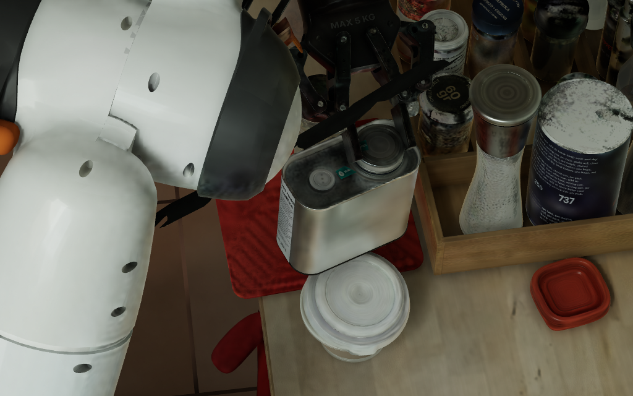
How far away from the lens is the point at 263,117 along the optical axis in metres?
1.07

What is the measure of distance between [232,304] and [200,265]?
0.289 feet

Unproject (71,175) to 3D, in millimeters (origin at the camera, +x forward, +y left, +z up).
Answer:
(1021, 139, 13)

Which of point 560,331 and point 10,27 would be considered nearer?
point 10,27

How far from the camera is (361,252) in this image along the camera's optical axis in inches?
61.72

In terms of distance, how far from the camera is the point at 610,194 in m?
1.65

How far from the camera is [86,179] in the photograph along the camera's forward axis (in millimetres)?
1021

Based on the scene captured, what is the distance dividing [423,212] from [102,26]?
26.40 inches

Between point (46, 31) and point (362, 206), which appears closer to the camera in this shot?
point (46, 31)

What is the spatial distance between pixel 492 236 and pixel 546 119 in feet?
0.40

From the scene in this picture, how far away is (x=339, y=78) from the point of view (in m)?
1.47

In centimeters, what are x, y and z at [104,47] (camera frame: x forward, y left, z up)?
(106.8, 12.6, 8.9)

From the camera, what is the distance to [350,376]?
1618 mm

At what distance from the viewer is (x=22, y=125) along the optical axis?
3.505 ft

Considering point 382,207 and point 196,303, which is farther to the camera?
point 196,303

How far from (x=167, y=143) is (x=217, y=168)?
33mm

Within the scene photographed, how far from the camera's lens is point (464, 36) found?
1700 millimetres
